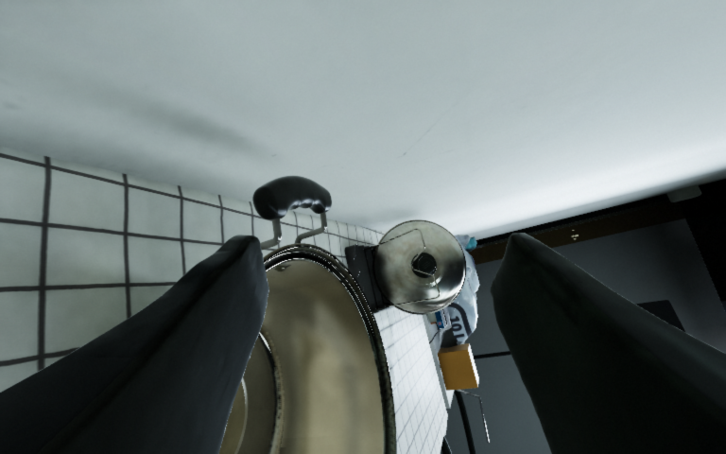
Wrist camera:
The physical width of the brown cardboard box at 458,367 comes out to 4.6 in.
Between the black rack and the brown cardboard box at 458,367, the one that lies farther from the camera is the brown cardboard box.
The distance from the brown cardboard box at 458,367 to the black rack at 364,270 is 25.2 in.
